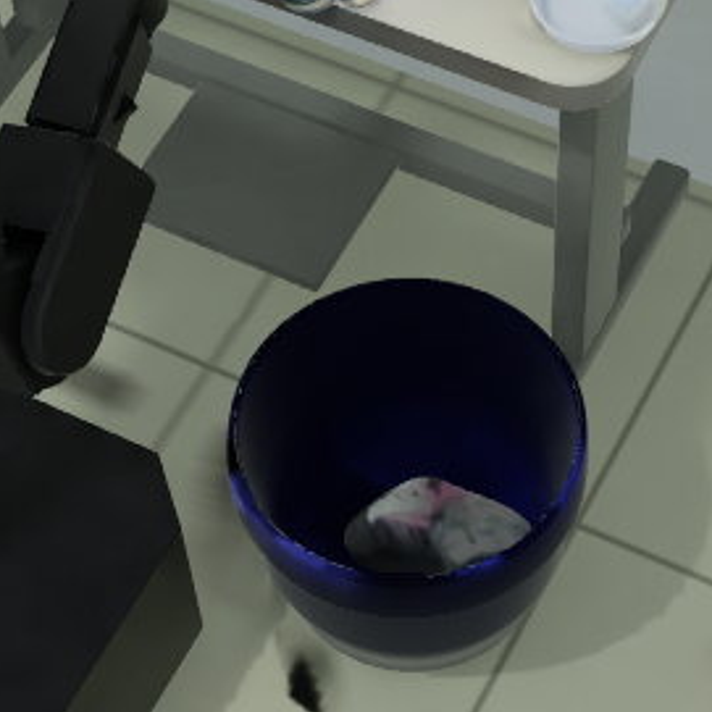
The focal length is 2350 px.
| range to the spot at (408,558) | 8 ft |
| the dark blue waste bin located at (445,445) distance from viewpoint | 8 ft |
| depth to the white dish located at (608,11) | 6 ft |
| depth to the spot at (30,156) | 6 ft |
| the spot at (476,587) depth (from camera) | 7 ft |
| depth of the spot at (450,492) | 8 ft |
